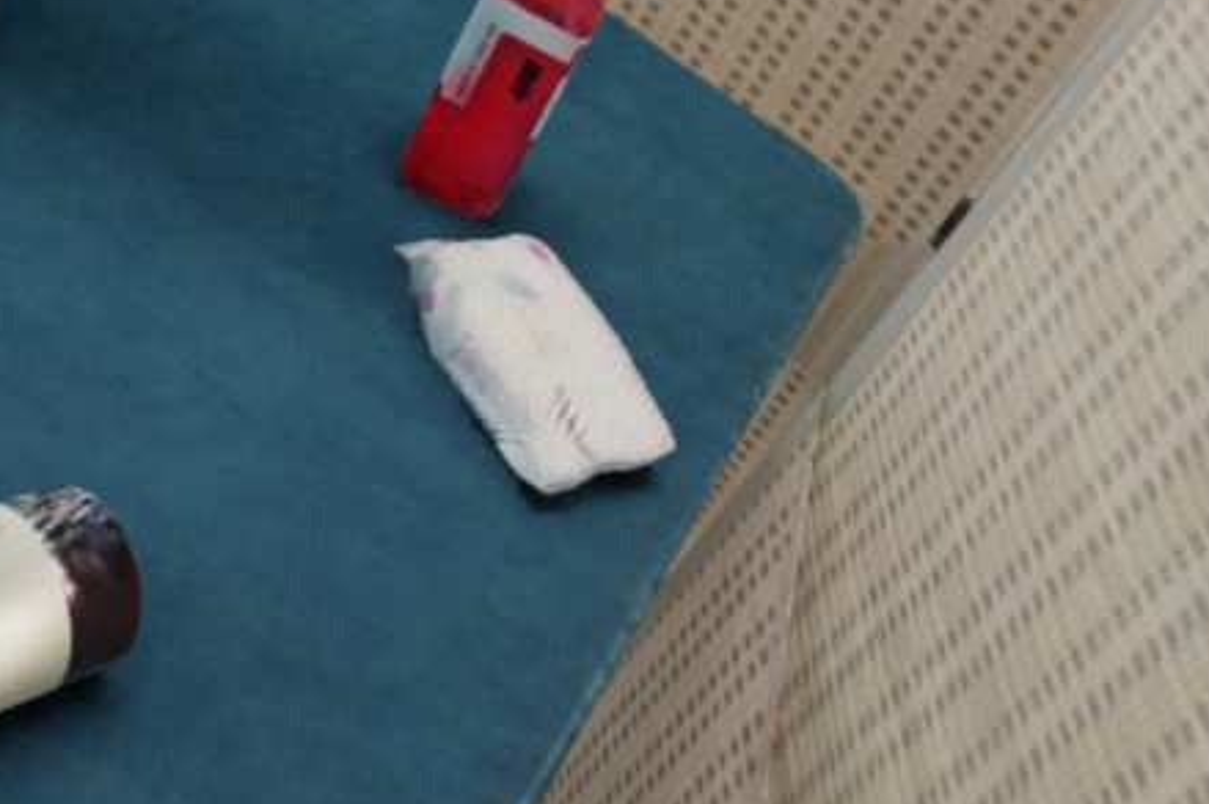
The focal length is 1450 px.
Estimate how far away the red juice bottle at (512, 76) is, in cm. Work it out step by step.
Physical size ≈ 5.9 cm
Edges: (454, 47), (559, 99)
Size in the image = sqrt((559 - 454)^2 + (99 - 47)^2) = 117 px
Depth = focal length * physical size / size in the image = 1450 * 5.9 / 117 = 73.1 cm
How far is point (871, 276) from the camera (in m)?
1.435
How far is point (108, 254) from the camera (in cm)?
65.0
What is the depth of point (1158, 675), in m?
0.602
